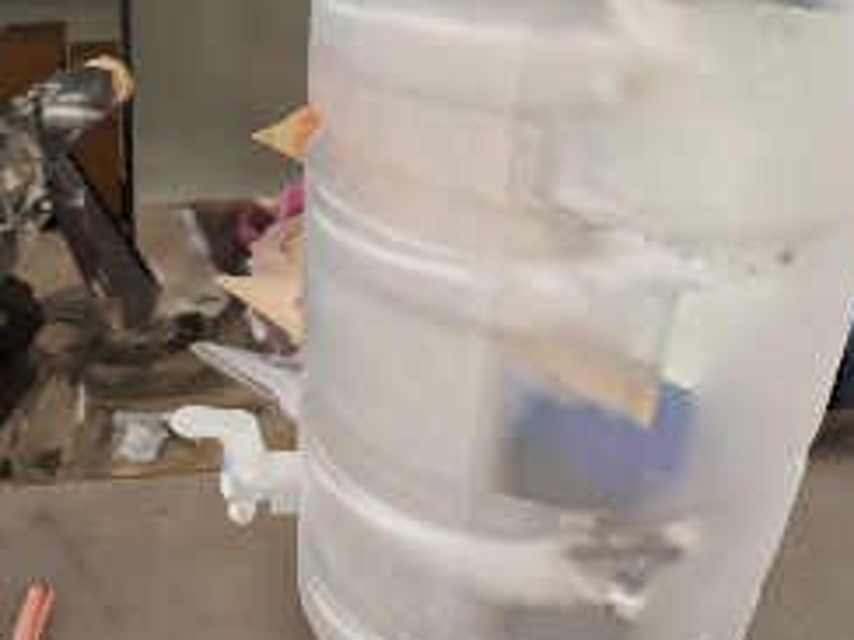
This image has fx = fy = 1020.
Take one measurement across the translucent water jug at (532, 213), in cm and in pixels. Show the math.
True size ≈ 24.3 cm
Endpoints: (310, 140), (853, 319)
Size in pixels = sqrt((853 - 310)^2 + (319 - 140)^2) = 572 px
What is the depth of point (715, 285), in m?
0.361
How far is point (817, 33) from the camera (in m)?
0.322
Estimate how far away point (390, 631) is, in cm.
49.2
